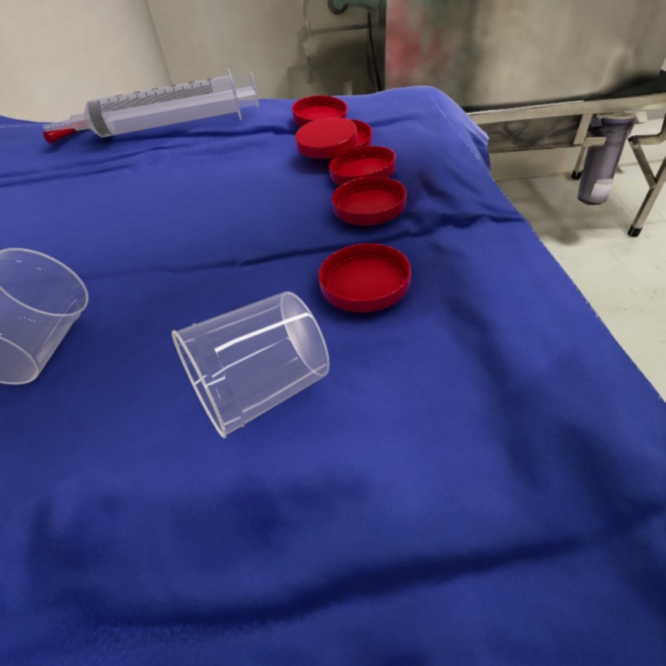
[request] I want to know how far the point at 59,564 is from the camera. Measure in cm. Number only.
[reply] 16.3
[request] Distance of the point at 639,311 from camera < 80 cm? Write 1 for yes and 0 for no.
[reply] 0
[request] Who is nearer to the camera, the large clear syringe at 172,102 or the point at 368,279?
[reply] point at 368,279
